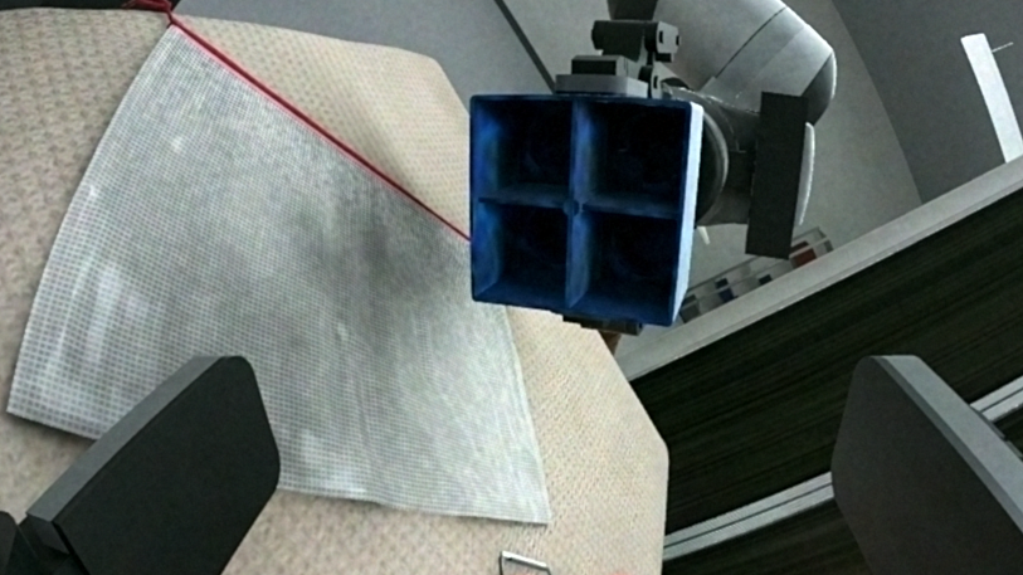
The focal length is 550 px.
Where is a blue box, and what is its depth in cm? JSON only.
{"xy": [602, 251], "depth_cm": 18.9}
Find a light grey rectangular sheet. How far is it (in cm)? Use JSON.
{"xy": [349, 350], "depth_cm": 27.8}
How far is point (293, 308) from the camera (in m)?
0.250
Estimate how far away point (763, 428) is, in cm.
78.9
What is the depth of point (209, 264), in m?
0.209
